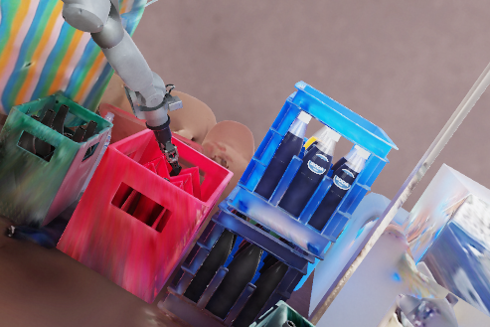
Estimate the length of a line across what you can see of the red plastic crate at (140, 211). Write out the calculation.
Physical span ≈ 32.0 cm
Opposite edges: (91, 178), (193, 239)
Span in pixels = sqrt((193 - 91)^2 + (239 - 178)^2) = 119 px
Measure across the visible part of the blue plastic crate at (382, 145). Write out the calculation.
Physical span ≈ 30.8 cm
Opposite edges: (261, 141), (361, 200)
Span in pixels = sqrt((361 - 261)^2 + (200 - 141)^2) = 116 px
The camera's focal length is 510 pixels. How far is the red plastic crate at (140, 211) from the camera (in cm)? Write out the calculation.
Depth = focal length * physical span / span in pixels = 510 * 32.0 / 119 = 137.1 cm
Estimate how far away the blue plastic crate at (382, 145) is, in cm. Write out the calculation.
Depth = focal length * physical span / span in pixels = 510 * 30.8 / 116 = 135.4 cm
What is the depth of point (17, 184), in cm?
141.0
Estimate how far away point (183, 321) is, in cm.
145.7
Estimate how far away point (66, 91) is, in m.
1.643
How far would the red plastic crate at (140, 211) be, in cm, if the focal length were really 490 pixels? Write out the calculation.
Depth = focal length * physical span / span in pixels = 490 * 32.0 / 119 = 131.8 cm
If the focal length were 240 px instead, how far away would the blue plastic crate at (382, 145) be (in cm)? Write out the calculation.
Depth = focal length * physical span / span in pixels = 240 * 30.8 / 116 = 63.7 cm
